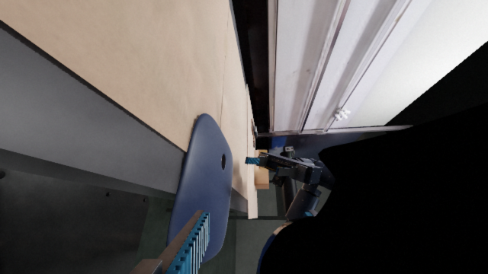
**Tell me the along-axis distance from the gripper's tips to point (173,4). In inches, please.**
About 3.0 inches

**Lateral offset, tool tip to point (171,124)? In inches, please.**
Left by 3.1 inches

**Does point (173,4) sit on the left-hand side of the gripper in this picture? Answer yes or no.**
Yes

**Should the jaws be shifted right to match up with point (290,170)? Answer yes or no.**
Yes

**Compute the distance along the gripper's forward axis from the finger tips to point (290,170). In inches, please.**
About 11.1 inches

